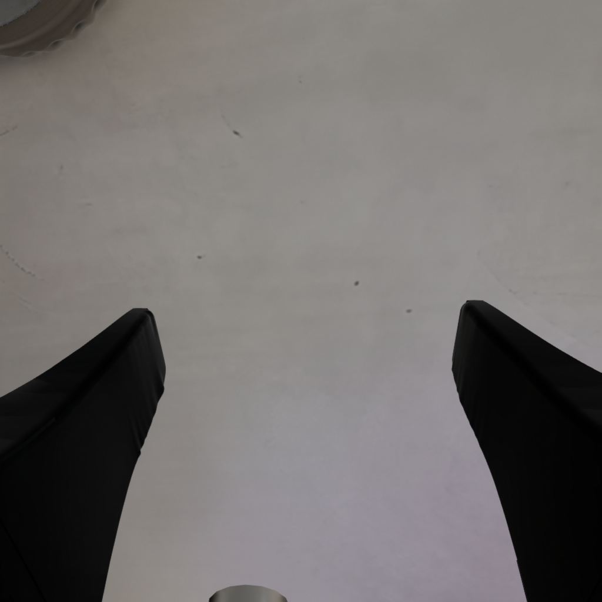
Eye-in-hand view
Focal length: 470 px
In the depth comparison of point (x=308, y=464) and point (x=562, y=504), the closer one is point (x=562, y=504).
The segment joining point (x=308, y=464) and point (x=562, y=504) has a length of 8.9 inches.
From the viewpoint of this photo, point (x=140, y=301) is 11.8 inches away.
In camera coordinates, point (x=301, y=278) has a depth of 11.3 inches.
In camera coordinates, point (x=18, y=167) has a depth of 12.4 inches.
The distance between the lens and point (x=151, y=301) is 11.8 inches.
